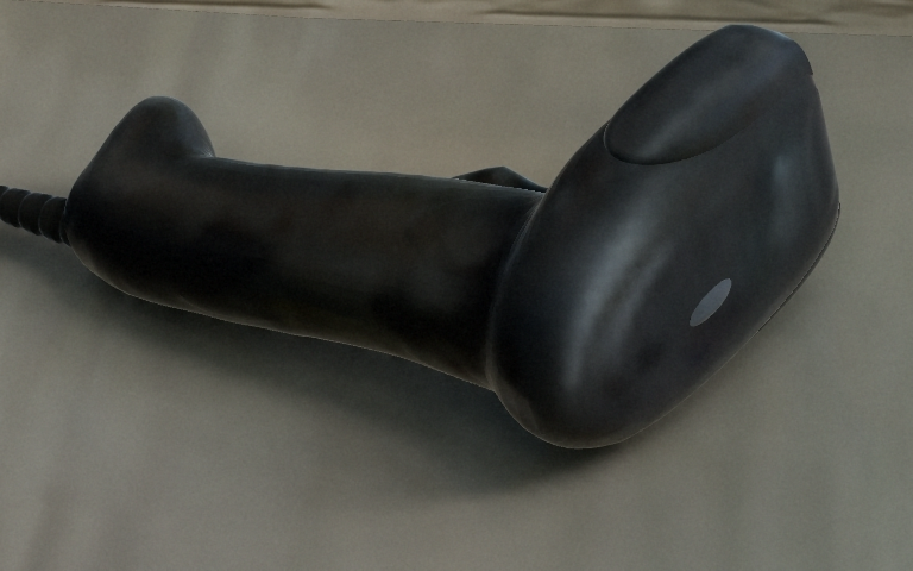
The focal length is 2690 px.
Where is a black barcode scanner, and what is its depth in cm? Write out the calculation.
Pixel: (518, 309)
Opposite edges: (146, 300), (840, 213)
Size in pixels = √((840 - 146)² + (300 - 213)²) = 699 px
Actual size ≈ 15.4 cm
Depth = focal length · actual size / size in pixels = 2690 · 15.4 / 699 = 59.3 cm
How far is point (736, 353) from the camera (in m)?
0.593
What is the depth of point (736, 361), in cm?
59.1
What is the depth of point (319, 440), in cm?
57.9
